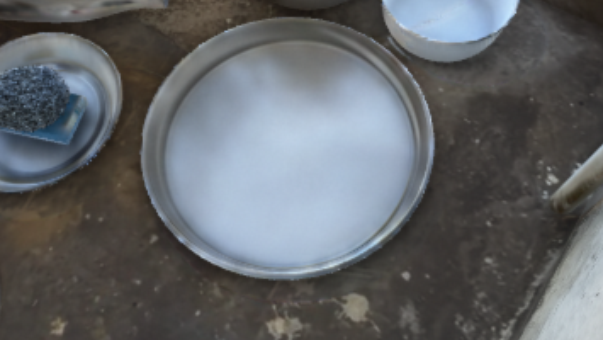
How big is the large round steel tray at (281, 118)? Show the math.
Physical size ~ 28.2 cm
Edges: (141, 148), (433, 148)
Apparent size = 433 - 141 = 292 px
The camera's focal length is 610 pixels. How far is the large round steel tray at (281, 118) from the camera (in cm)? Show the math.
Distance from the camera = focal length * physical size / apparent size = 610 * 28.2 / 292 = 58.9 cm
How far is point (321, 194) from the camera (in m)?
0.576
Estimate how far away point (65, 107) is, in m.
0.598
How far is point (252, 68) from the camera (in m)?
0.655
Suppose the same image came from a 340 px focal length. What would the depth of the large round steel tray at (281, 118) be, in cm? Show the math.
Distance from the camera = focal length * physical size / apparent size = 340 * 28.2 / 292 = 32.8 cm
